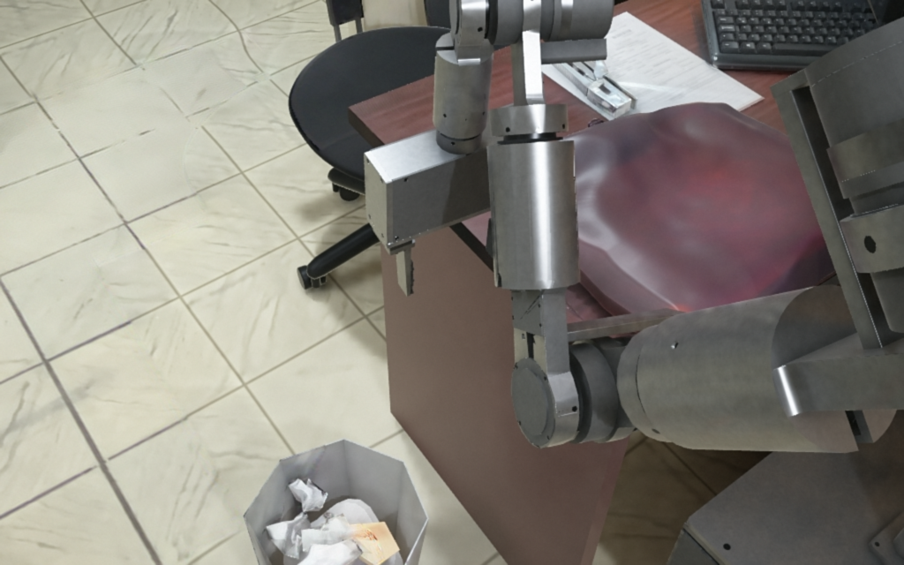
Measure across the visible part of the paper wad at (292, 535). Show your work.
Actual size ≈ 5.5 cm
Edge pixels: (286, 520), (299, 552)
Size in pixels = sqrt((299 - 286)^2 + (552 - 520)^2) = 35 px
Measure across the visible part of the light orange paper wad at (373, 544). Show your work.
Actual size ≈ 7.1 cm
Edge pixels: (358, 524), (386, 560)
Size in pixels = sqrt((386 - 358)^2 + (560 - 524)^2) = 46 px
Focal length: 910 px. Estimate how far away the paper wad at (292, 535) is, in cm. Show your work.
Depth = focal length * actual size / size in pixels = 910 * 5.5 / 35 = 143.0 cm
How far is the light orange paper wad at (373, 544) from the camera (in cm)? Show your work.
Depth = focal length * actual size / size in pixels = 910 * 7.1 / 46 = 140.5 cm
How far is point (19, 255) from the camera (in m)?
2.10
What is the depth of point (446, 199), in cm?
81.5
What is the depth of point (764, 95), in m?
1.32
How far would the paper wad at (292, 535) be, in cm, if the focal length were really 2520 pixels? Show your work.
Depth = focal length * actual size / size in pixels = 2520 * 5.5 / 35 = 396.0 cm
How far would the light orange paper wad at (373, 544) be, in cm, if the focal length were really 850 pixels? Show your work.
Depth = focal length * actual size / size in pixels = 850 * 7.1 / 46 = 131.2 cm
